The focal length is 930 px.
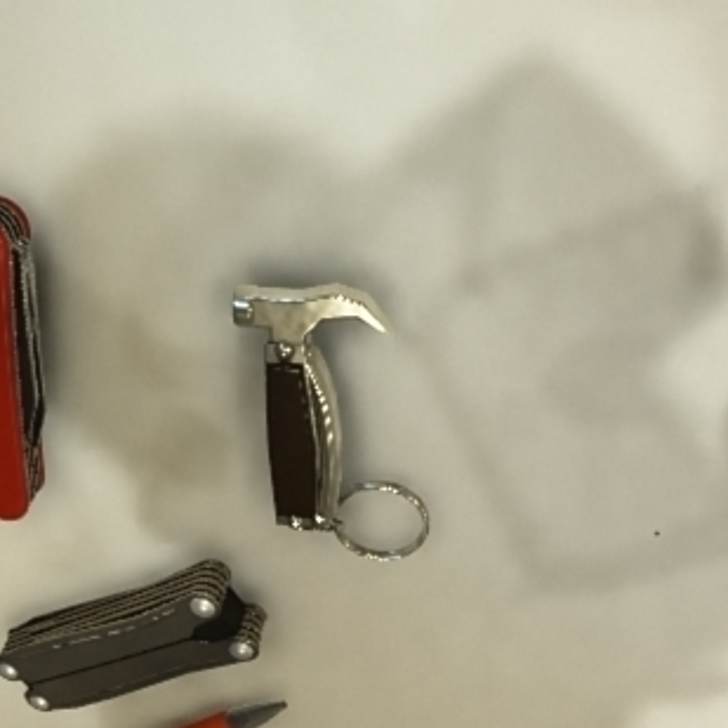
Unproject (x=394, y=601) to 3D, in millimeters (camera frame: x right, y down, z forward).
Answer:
(8, 69, 262)

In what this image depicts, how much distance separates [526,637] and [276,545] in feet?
0.257

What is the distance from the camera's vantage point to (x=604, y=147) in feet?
0.623

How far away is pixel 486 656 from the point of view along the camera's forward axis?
0.270 metres

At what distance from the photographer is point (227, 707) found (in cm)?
29.5

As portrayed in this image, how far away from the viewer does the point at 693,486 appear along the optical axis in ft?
0.759

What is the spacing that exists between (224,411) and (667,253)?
4.55 inches

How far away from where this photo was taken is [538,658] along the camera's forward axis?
10.57 inches

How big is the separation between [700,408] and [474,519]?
6.6 centimetres

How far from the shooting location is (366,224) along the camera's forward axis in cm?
20.5

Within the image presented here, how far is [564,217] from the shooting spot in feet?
0.653

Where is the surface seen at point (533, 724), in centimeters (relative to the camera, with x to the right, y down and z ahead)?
(5.2, 11.9, 28.5)

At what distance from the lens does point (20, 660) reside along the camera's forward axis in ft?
0.896
